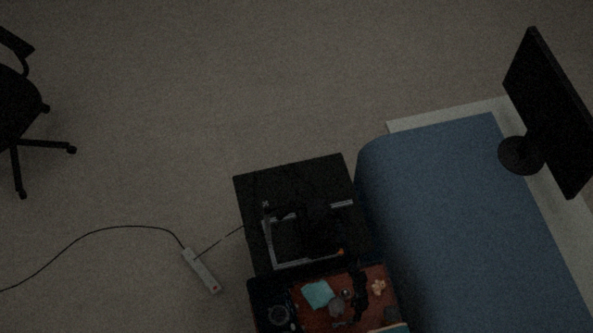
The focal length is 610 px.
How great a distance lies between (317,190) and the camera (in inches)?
106.03

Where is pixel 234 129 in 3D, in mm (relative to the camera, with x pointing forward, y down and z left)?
(3636, -219, 369)

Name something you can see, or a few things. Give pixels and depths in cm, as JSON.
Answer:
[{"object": "light turquoise folded cloth", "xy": [318, 297], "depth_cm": 238.8}, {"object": "dark navy toy stove", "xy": [276, 315], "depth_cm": 231.2}, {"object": "power strip", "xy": [201, 270], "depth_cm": 313.8}]

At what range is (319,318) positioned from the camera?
2.354 meters

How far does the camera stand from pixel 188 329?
3.015 m

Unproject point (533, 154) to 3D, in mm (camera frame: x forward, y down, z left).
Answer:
(2603, -54, -1015)

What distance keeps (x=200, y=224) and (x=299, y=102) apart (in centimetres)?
99.4

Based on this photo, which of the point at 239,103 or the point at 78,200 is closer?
the point at 78,200

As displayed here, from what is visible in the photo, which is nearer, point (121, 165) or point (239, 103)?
point (121, 165)

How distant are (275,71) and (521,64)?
5.793ft

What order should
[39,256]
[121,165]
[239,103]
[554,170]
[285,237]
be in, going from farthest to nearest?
[239,103], [121,165], [39,256], [285,237], [554,170]

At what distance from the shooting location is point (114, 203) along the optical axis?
3.381m

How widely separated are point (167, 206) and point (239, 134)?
61.4cm

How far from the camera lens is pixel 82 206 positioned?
3.369 meters

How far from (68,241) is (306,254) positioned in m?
1.472

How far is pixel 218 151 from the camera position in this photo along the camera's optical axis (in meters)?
3.558

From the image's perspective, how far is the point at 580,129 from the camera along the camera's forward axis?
2162 millimetres

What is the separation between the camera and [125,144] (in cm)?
358.1
